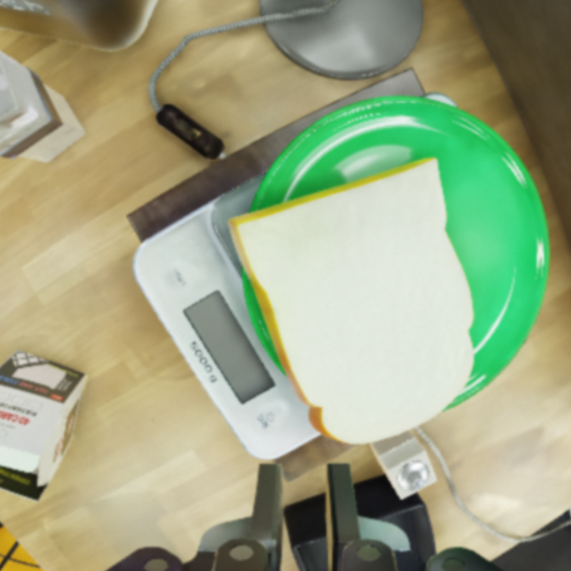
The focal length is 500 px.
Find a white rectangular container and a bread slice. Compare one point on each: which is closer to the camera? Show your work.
White rectangular container: at (395, 462), depth ≈ 41.4 cm
Bread slice: at (376, 316), depth ≈ 23.9 cm
Compare the depths: 23.9 < 41.4
Closer: bread slice
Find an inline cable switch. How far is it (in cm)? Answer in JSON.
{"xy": [185, 130], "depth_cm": 36.9}
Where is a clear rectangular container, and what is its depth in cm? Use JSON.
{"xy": [17, 122], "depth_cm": 25.0}
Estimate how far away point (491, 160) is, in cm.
25.0
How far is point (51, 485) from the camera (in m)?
0.448
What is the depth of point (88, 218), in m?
0.392
